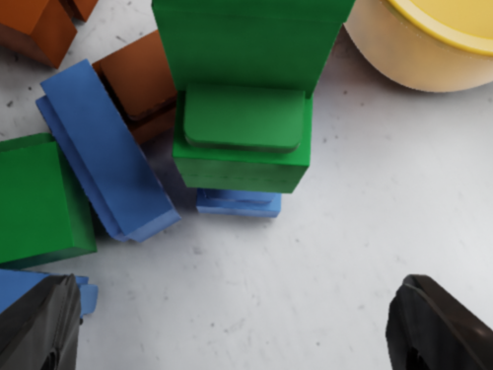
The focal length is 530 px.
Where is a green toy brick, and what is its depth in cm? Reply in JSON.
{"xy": [268, 143], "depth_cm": 11.6}
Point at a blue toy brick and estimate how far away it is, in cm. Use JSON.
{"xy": [105, 159], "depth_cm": 18.5}
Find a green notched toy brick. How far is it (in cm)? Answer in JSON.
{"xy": [294, 47], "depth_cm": 9.7}
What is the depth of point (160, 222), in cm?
19.4
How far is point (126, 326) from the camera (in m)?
0.21
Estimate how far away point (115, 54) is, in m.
0.20
